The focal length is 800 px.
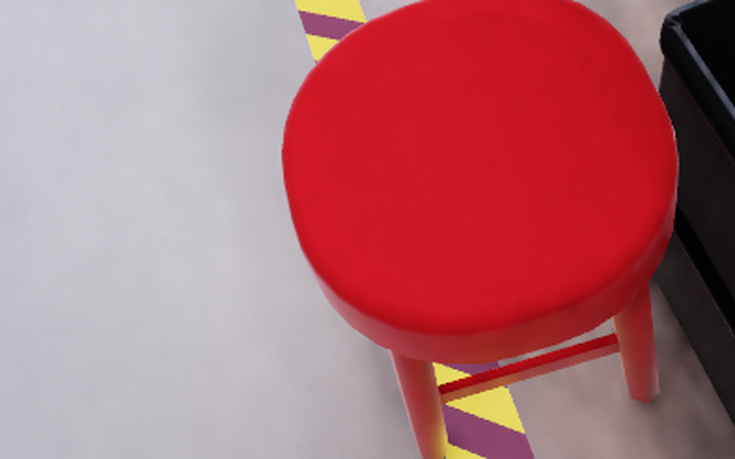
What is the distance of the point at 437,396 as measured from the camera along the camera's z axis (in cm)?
79.1

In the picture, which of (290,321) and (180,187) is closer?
(290,321)

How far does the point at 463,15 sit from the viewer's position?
2.131ft

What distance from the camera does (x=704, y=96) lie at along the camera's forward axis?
610mm

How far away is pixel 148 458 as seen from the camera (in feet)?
3.390

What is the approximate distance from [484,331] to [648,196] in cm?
14.6

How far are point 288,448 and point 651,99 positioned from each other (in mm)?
633

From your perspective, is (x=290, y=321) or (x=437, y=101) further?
(x=290, y=321)

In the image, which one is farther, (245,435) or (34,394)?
(34,394)

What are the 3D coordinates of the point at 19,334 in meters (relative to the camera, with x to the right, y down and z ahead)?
(-0.496, 0.150, 1.148)

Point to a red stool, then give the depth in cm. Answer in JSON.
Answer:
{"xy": [491, 159], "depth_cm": 59.1}

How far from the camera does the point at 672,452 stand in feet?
2.975

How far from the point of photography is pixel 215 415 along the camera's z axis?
1038mm

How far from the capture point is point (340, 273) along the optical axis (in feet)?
1.896

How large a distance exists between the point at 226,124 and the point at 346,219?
0.676 metres

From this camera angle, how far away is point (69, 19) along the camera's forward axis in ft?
4.556

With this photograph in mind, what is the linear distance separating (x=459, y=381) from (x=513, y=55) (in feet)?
1.098

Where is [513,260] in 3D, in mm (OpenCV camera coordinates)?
(101, 21, 555)
